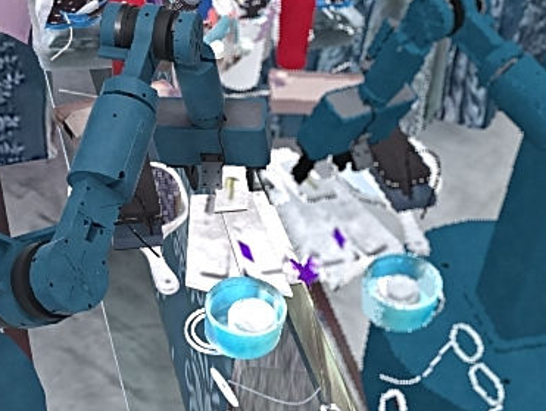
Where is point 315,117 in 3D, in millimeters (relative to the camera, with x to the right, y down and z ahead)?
(49, -102, 1217)

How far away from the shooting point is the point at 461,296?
2.956 feet

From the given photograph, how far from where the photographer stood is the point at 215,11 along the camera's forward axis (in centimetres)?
161.0

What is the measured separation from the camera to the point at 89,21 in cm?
163.3

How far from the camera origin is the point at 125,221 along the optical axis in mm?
1309

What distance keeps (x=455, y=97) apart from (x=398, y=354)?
310 mm

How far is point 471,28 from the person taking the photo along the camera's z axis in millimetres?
823

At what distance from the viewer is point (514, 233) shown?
2.615 ft

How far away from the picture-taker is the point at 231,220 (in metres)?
1.40

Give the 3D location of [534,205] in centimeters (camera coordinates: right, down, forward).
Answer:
(19.1, 0.0, 76.2)

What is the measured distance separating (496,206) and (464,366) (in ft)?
0.55

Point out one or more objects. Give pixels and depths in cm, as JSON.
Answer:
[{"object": "blue jar", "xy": [245, 329], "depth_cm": 122.1}, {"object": "black blue packet", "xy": [81, 11], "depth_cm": 166.1}, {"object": "white flat strip", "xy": [286, 261], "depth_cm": 133.6}]

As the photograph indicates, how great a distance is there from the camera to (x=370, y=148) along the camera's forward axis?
1064 millimetres
